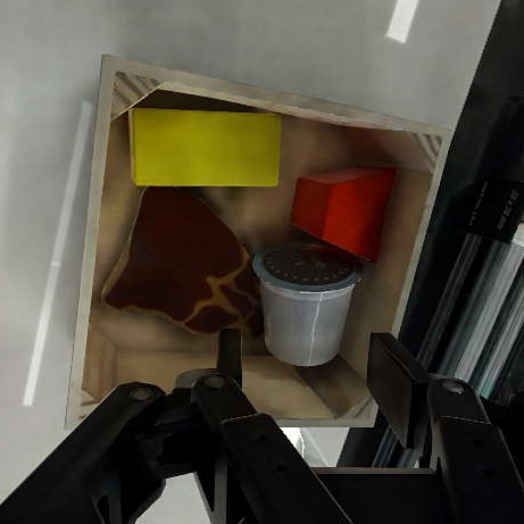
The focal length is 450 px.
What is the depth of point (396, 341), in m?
0.152
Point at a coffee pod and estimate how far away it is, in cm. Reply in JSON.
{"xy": [304, 279], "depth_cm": 19.4}
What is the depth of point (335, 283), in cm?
19.2
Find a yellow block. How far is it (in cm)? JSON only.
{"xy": [159, 139], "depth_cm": 17.7}
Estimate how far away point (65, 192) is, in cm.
20.5
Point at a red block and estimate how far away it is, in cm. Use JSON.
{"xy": [359, 192], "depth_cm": 19.4}
